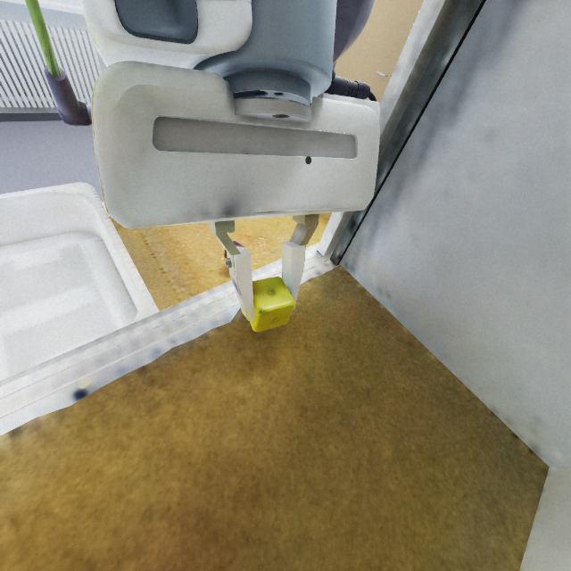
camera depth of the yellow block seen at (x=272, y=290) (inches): 8.7
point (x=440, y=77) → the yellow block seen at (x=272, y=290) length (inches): 8.3
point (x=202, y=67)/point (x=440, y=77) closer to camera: point (x=202, y=67)
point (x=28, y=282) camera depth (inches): 18.8
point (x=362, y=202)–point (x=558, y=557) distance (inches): 11.7
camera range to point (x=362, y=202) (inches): 8.4
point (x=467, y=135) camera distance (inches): 7.6
